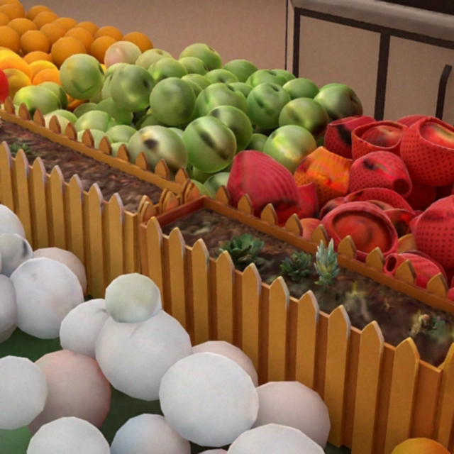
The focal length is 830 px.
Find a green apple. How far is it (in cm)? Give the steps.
Position in the image: (209, 151)
Endpoints: (202, 117), (217, 170)
Apparent size = sqrt((217 - 202)**2 + (170 - 117)**2) = 55 px
True size ~ 7.7 cm
Depth = focal length * true size / apparent size = 830 * 7.7 / 55 = 116.2 cm
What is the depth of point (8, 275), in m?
0.946
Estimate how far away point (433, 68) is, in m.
2.968
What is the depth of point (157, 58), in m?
1.576
